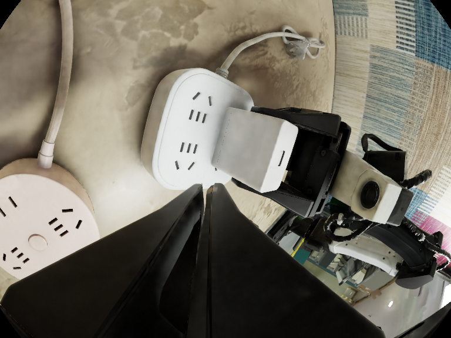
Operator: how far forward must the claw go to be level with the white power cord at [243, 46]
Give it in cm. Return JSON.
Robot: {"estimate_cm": 12.3}
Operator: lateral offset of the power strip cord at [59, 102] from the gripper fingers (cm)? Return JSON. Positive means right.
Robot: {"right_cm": -8.7}
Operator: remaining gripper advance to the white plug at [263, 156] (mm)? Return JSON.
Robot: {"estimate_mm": 44}
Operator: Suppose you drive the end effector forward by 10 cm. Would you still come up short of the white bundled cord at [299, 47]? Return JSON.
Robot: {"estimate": true}
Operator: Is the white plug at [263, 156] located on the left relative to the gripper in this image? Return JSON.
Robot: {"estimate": false}
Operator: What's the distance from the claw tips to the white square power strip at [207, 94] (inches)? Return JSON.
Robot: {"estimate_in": 3.2}
